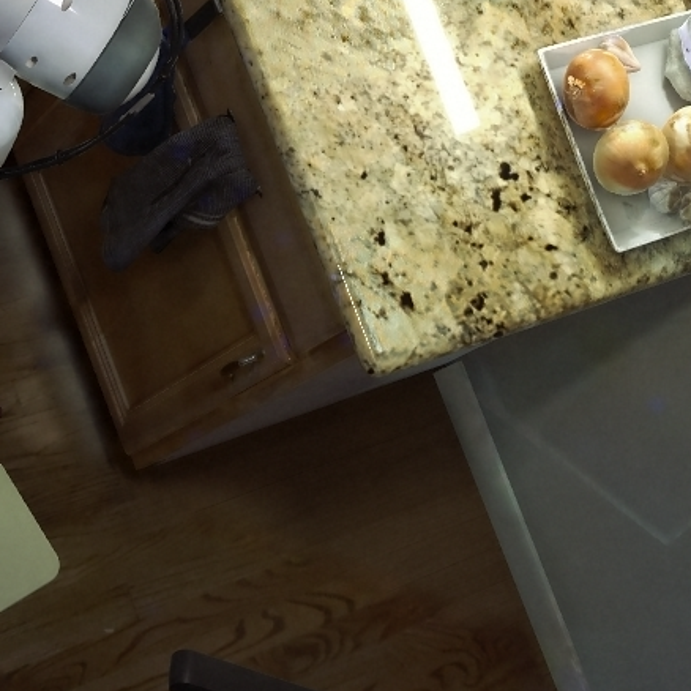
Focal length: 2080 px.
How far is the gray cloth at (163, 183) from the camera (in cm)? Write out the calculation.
Actual size ≈ 10.4 cm
Endpoints: (149, 153), (186, 229)
Size in pixels = sqrt((186 - 149)^2 + (229 - 153)^2) = 85 px
Distance = focal length * actual size / size in pixels = 2080 * 10.4 / 85 = 254.5 cm
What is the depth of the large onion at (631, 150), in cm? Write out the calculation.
Actual size ≈ 9.0 cm
Endpoints: (631, 119), (631, 194)
Size in pixels = 194 - 119 = 75 px
Distance = focal length * actual size / size in pixels = 2080 * 9.0 / 75 = 249.6 cm
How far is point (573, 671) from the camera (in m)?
3.398
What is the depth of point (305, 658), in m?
3.231
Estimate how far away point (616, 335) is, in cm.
309.1
